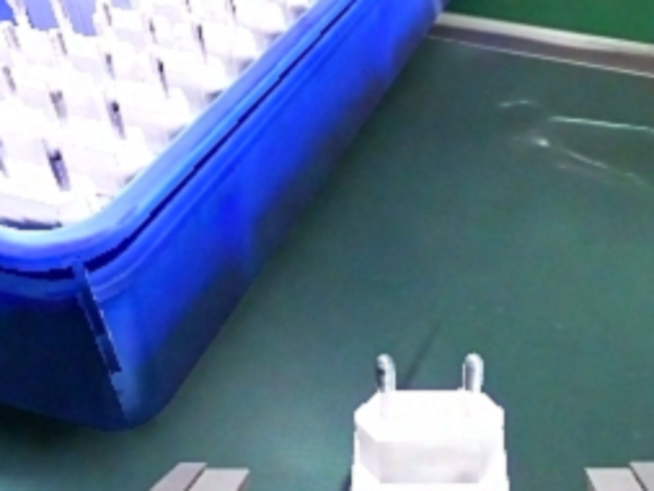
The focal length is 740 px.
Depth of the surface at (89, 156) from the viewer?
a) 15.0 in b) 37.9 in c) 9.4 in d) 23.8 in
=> c
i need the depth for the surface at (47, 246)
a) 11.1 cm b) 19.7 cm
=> b
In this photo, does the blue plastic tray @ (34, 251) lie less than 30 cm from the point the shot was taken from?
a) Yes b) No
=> a
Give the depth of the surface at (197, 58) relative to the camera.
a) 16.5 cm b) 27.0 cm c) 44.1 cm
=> b
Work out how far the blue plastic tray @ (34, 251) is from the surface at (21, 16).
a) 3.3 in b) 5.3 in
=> b
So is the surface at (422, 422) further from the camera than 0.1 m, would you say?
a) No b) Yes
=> b
